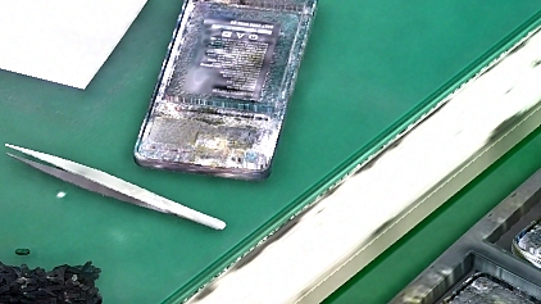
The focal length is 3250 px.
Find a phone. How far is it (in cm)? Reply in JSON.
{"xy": [205, 105], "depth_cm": 176.4}
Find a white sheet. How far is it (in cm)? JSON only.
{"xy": [90, 21], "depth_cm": 183.6}
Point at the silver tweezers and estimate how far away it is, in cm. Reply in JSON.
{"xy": [89, 177], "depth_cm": 171.4}
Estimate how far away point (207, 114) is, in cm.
175.9
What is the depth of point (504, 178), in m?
1.740
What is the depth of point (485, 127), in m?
1.751
